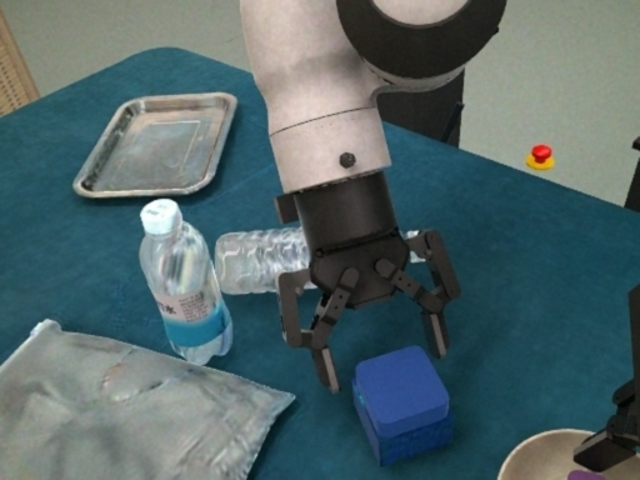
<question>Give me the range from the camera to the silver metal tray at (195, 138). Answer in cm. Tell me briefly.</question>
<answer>Roughly 87.6cm from the viewpoint.</answer>
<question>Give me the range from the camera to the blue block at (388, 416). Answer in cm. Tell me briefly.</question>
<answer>Roughly 44.9cm from the viewpoint.</answer>
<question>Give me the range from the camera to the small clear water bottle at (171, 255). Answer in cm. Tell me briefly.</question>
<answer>Roughly 47.8cm from the viewpoint.</answer>
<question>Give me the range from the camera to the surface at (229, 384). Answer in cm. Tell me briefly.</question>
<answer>Roughly 52.2cm from the viewpoint.</answer>
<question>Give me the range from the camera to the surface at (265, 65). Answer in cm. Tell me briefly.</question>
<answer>Roughly 44.2cm from the viewpoint.</answer>
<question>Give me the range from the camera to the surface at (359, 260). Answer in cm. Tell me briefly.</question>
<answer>Roughly 47.4cm from the viewpoint.</answer>
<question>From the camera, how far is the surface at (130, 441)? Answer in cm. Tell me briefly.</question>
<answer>Somewhere near 48.8cm.</answer>
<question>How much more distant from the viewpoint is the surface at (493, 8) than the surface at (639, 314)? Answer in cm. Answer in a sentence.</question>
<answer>That's about 4.6cm.</answer>
